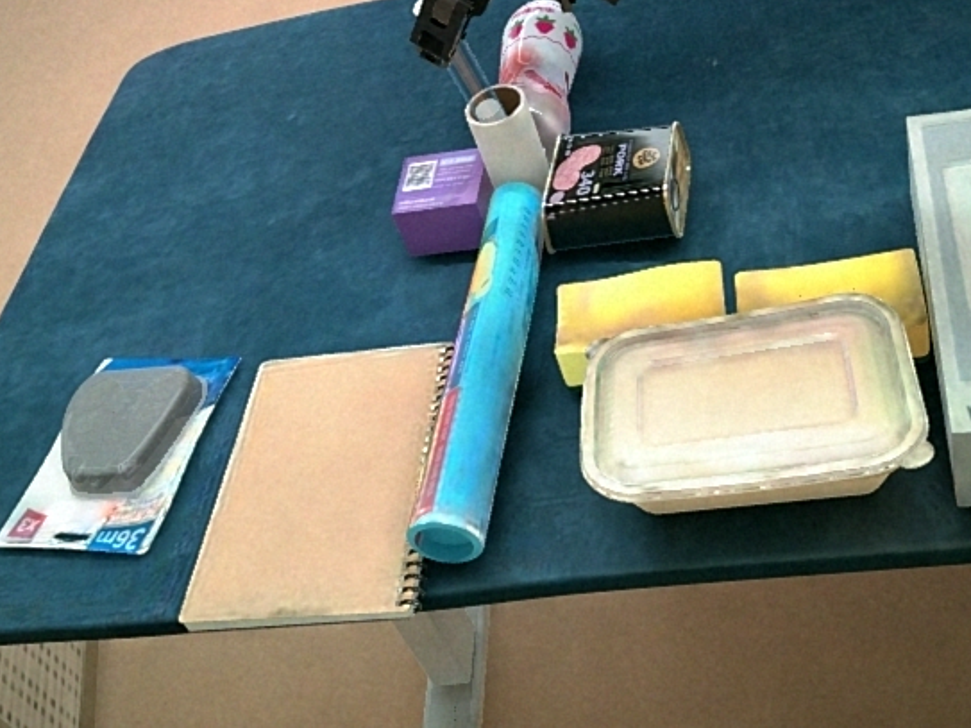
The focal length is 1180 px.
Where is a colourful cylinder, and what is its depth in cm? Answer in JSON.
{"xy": [447, 510], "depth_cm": 67.6}
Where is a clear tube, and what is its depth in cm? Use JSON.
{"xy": [489, 102], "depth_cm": 82.5}
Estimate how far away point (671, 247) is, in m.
0.842
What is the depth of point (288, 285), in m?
0.933
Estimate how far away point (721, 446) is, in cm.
63.4
